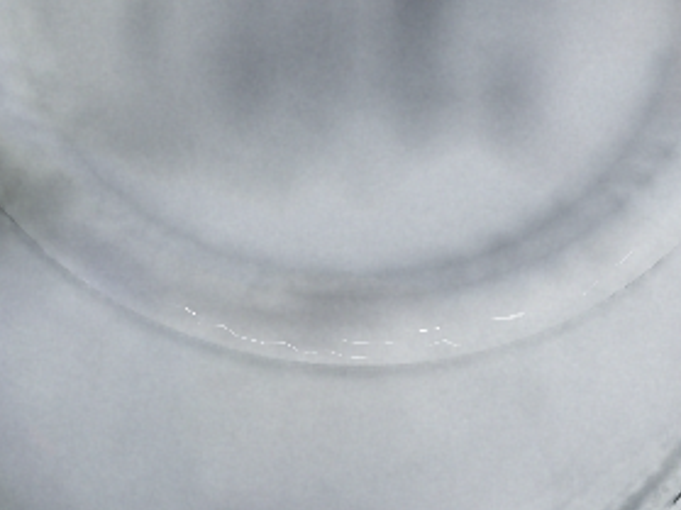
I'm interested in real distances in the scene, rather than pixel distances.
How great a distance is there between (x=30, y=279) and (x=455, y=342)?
29 mm

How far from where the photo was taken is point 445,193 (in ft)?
0.390

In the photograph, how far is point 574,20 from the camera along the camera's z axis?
0.409 ft

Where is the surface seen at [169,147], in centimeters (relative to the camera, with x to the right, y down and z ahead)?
(-1.2, -0.7, 11.9)

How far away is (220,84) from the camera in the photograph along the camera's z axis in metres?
0.121

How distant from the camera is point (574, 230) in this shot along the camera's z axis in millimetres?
116

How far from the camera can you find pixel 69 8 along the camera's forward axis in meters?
0.123

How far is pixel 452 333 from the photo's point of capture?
112mm

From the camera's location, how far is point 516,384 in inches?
4.63

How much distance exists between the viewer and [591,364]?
0.120 m

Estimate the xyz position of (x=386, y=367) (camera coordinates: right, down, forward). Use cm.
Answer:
(0.3, 0.7, 11.3)

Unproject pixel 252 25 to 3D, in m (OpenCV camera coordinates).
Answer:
(-0.006, -0.016, 0.123)

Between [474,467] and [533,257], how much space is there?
1.6 cm

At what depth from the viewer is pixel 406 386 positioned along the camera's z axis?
115 millimetres

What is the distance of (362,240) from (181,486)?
0.071 ft
